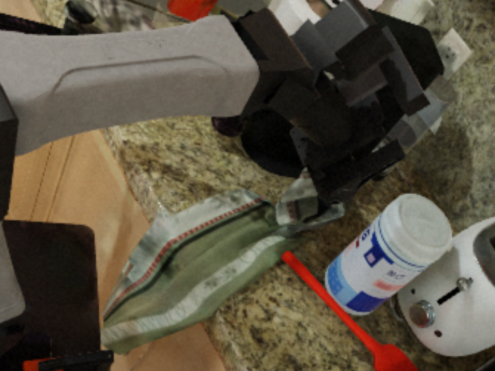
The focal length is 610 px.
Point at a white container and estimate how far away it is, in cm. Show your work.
Location: (376, 281)
Endpoints: (331, 296), (441, 209)
Apparent size = sqrt((441 - 331)^2 + (296 - 209)^2) = 140 px
Real size: about 22.8 cm
Depth = focal length * real size / apparent size = 610 * 22.8 / 140 = 99.3 cm
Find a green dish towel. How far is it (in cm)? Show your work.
Location: (228, 257)
Endpoints: (181, 210), (242, 288)
Apparent size = sqrt((242 - 181)^2 + (288 - 210)^2) = 99 px
Real size: about 15.5 cm
Depth = focal length * real size / apparent size = 610 * 15.5 / 99 = 95.5 cm
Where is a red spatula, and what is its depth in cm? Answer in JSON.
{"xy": [395, 370], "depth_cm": 97.1}
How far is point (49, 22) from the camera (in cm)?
108.9
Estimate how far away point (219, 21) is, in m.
0.468
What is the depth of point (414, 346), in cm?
103.3
